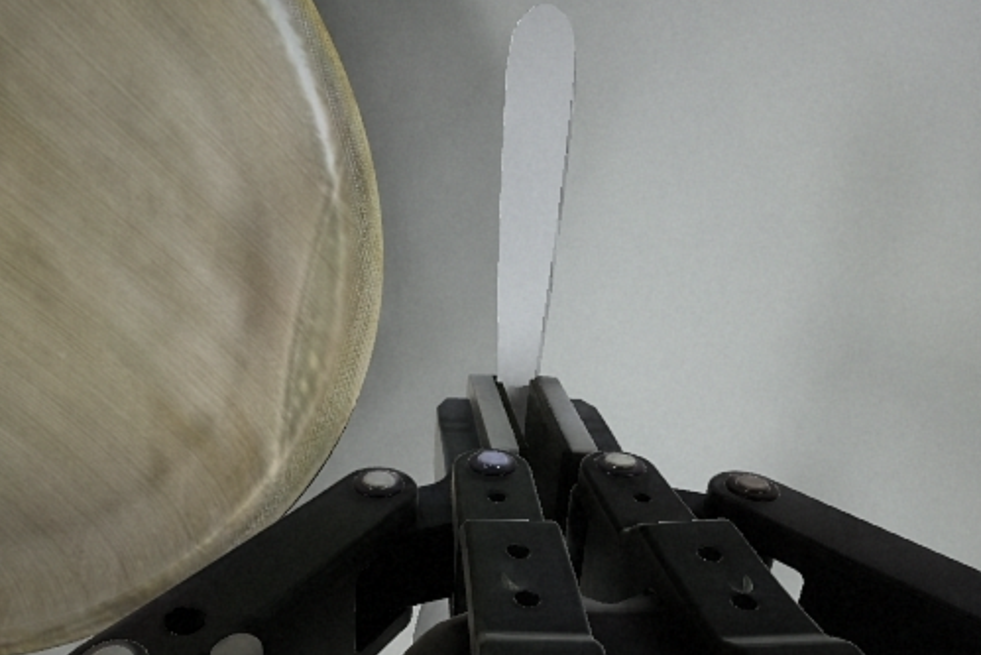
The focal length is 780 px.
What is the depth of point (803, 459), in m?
0.278
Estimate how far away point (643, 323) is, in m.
0.255
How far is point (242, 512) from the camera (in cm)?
23.4
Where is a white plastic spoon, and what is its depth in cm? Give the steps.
Pixel: (531, 113)
Opposite edges: (499, 217), (559, 220)
Apparent size = sqrt((559 - 499)^2 + (220 - 217)^2) = 60 px
Real size ≈ 1.1 cm
Distance from the camera = focal length * real size / apparent size = 780 * 1.1 / 60 = 14.3 cm
